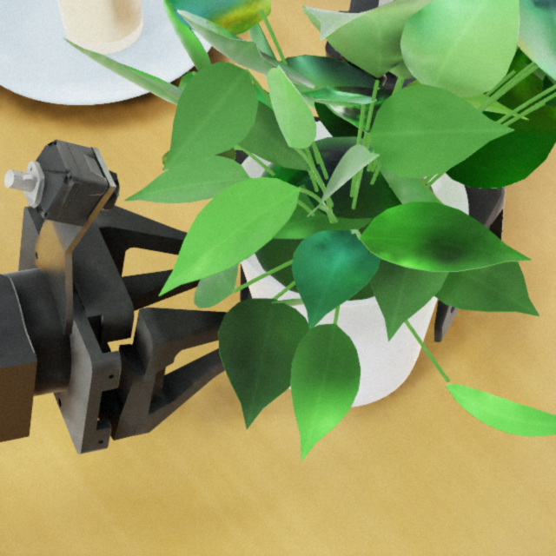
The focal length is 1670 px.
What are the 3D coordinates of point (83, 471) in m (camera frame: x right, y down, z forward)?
(-0.095, 0.094, 0.814)

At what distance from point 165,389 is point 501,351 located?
18.7 centimetres

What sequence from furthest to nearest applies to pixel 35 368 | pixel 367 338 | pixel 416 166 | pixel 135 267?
1. pixel 135 267
2. pixel 367 338
3. pixel 35 368
4. pixel 416 166

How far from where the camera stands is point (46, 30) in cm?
101.8

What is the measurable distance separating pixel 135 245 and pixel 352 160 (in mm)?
139

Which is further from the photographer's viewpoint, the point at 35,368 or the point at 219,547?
the point at 219,547

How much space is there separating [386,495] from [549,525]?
78 mm

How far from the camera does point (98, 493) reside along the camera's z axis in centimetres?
80.5

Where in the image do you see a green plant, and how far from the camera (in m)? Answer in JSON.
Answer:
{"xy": [345, 317], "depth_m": 0.755}

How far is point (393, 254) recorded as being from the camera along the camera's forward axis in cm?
66.4

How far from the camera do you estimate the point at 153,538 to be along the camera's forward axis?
78.8 cm

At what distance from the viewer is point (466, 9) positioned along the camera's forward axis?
2.047ft

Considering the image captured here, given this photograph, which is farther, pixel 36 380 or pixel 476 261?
pixel 36 380

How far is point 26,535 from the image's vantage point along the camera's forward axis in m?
0.792

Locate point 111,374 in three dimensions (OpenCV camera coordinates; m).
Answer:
(-0.071, 0.042, 0.715)

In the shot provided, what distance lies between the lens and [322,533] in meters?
0.786

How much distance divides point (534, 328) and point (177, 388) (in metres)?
0.204

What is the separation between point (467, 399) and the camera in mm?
720
